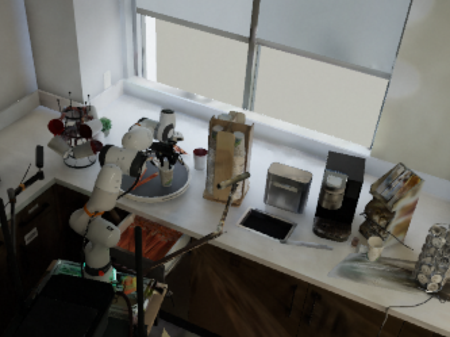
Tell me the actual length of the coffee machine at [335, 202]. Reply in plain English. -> It's 0.36 meters long.
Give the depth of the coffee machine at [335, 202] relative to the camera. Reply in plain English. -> Somewhere near 2.78 meters.
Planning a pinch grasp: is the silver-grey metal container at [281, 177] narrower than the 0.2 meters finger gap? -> no
